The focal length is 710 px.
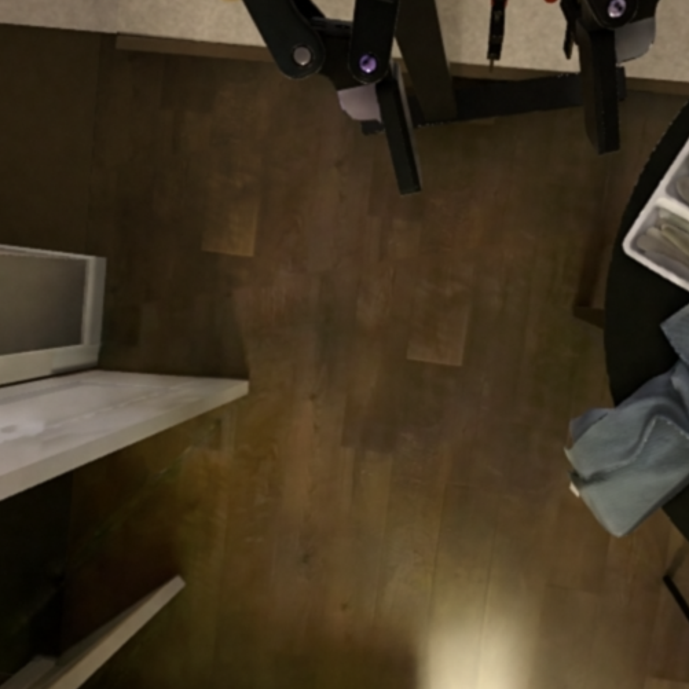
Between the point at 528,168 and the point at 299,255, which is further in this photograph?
the point at 299,255

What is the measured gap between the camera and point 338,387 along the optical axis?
1953 millimetres

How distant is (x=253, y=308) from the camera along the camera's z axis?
1986mm

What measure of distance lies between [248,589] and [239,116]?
131.4 cm

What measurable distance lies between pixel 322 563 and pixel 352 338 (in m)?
0.638

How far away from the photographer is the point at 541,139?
179.1 cm

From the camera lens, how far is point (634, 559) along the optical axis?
1.820 m

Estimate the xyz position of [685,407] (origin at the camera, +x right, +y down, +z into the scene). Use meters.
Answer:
(0.515, 0.096, 1.036)

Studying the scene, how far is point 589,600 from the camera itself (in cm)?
185.3

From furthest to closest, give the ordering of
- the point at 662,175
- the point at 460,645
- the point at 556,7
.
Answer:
the point at 460,645 > the point at 556,7 > the point at 662,175

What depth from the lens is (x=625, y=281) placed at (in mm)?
1086

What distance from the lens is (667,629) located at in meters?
1.815

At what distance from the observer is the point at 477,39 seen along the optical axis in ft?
5.896

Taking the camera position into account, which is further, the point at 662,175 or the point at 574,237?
the point at 574,237

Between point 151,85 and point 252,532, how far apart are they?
1260mm

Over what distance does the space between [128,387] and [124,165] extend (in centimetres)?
63.2

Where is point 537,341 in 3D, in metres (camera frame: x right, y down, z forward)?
(0.505, -0.007, 1.831)
